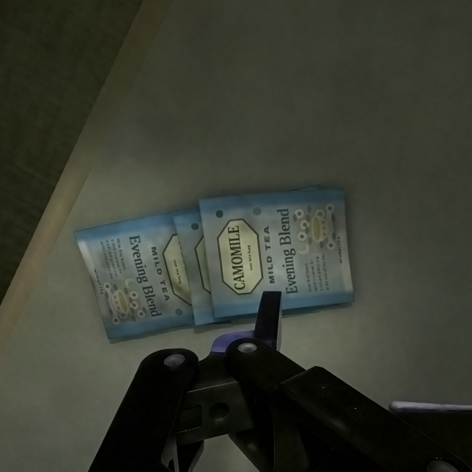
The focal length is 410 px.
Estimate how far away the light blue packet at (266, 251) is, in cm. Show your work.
Physical size ≈ 7.6 cm
Opposite edges: (206, 258), (347, 242)
Apparent size = √((347 − 206)² + (258 − 242)²) = 142 px
Depth = focal length × physical size / apparent size = 410 × 7.6 / 142 = 21.9 cm
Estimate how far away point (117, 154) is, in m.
0.216
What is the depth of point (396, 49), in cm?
19.6
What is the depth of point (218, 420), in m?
0.104
